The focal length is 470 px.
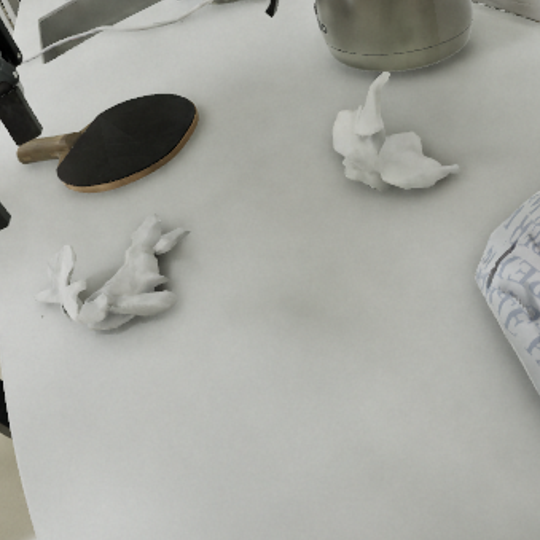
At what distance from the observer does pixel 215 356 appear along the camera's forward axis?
274 mm

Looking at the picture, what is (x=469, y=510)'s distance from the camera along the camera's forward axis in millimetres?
178

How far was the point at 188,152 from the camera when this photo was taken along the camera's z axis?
16.58 inches

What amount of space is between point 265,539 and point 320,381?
0.288 feet

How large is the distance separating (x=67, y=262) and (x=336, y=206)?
19.2 cm

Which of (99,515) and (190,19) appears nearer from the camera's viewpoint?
(99,515)

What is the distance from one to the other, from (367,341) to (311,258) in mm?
72

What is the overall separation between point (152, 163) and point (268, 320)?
21.3 cm

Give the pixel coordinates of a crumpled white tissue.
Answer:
(112, 311)

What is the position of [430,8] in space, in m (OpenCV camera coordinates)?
(0.137, -0.228, 0.347)

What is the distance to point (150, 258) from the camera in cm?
32.7

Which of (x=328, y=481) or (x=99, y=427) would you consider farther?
(x=99, y=427)

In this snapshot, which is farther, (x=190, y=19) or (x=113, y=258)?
(x=190, y=19)

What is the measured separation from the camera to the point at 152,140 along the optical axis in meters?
0.437

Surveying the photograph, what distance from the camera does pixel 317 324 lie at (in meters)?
0.266

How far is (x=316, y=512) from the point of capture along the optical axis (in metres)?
0.202

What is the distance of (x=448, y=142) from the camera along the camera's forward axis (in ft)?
1.065

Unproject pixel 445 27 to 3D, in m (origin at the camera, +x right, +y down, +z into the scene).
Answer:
(0.156, -0.219, 0.363)

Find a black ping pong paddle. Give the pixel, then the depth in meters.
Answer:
[139, 139], 0.446 meters
